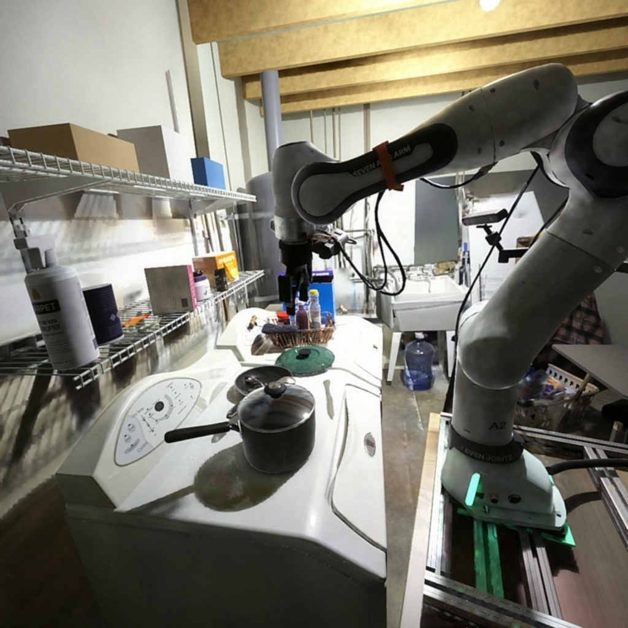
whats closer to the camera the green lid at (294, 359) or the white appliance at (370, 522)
white appliance

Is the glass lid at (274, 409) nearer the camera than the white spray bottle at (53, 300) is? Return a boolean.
false

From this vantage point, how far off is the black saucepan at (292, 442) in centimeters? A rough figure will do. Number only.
70

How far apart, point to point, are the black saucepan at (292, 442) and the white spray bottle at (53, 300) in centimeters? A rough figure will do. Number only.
55

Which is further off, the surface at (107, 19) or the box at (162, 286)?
surface at (107, 19)

